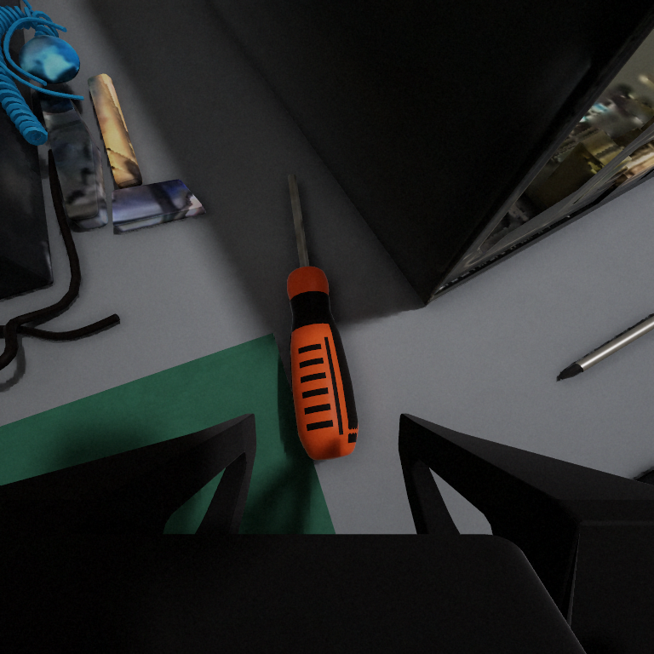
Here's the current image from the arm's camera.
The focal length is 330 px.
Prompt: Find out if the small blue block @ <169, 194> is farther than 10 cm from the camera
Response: yes

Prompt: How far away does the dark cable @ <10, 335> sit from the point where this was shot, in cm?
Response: 17 cm

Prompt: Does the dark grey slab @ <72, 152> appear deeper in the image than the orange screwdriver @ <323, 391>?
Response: yes

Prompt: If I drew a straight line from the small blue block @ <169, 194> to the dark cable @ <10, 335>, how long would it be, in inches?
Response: 5 in

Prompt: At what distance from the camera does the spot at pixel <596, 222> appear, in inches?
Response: 9 in

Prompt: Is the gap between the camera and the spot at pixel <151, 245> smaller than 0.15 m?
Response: no

